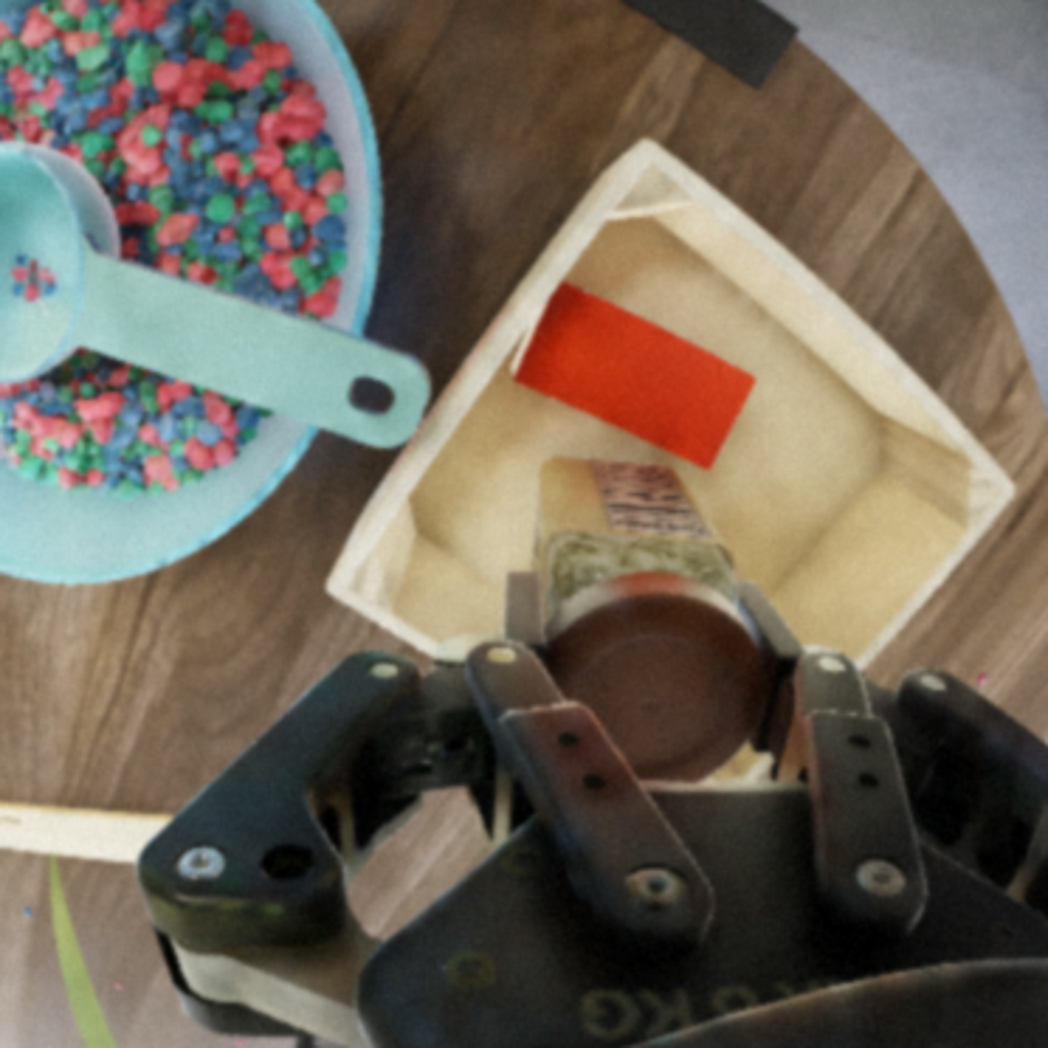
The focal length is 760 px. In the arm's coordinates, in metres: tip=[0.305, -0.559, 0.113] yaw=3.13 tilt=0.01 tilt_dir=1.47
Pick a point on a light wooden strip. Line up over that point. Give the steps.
Light wooden strip: pixel (83, 829)
Spot straight below the gripper: (595, 516)
Gap right in the image ≈ -0.211 m
Gap up in the image ≈ -0.155 m
Image right, in the arm's axes = (cos(yaw), sin(yaw)) = (cos(3.13), sin(3.13)) = (-1.000, 0.012)
Image up, in the arm's axes = (-sin(yaw), cos(yaw)) = (-0.012, -1.000)
Move = gap right × image right + gap up × image up = -0.211 × (-1.000, 0.012) + (-0.155) × (-0.012, -1.000) = (0.213, 0.152) m
Goal = tip + move = (0.305, -0.559) + (0.213, 0.152) = (0.518, -0.407) m
Distance to move = √(0.213² + 0.152²) = 0.262 m
Lined up before moving (within 0.02 m)? 0.262 ≥ 0.02, so no
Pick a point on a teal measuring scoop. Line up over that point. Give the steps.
Teal measuring scoop: pixel (46, 235)
Spot straight below the gripper: (595, 516)
Gap right in the image ≈ -0.154 m
Gap up in the image ≈ 0.088 m
Image right, in the arm's axes = (cos(yaw), sin(yaw)) = (cos(3.13), sin(3.13)) = (-1.000, 0.012)
Image up, in the arm's axes = (-sin(yaw), cos(yaw)) = (-0.012, -1.000)
Move = gap right × image right + gap up × image up = -0.154 × (-1.000, 0.012) + 0.088 × (-0.012, -1.000) = (0.153, -0.090) m
Goal = tip + move = (0.305, -0.559) + (0.153, -0.090) = (0.458, -0.649) m
Distance to move = √(0.153² + (-0.090)²) = 0.178 m
Lined up before moving (within 0.02 m)? 0.178 ≥ 0.02, so no
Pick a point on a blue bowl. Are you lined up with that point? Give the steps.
Blue bowl: pixel (102, 545)
Spot straight below the gripper: (595, 516)
Gap right in the image ≈ -0.134 m
Gap up in the image ≈ 0.003 m
Image right, in the arm's axes = (cos(yaw), sin(yaw)) = (cos(3.13), sin(3.13)) = (-1.000, 0.012)
Image up, in the arm's axes = (-sin(yaw), cos(yaw)) = (-0.012, -1.000)
Move = gap right × image right + gap up × image up = -0.134 × (-1.000, 0.012) + 0.003 × (-0.012, -1.000) = (0.134, -0.005) m
Goal = tip + move = (0.305, -0.559) + (0.134, -0.005) = (0.439, -0.564) m
Distance to move = √(0.134² + (-0.005)²) = 0.134 m
Lined up (within 0.02 m)? 0.134 ≥ 0.02, so no
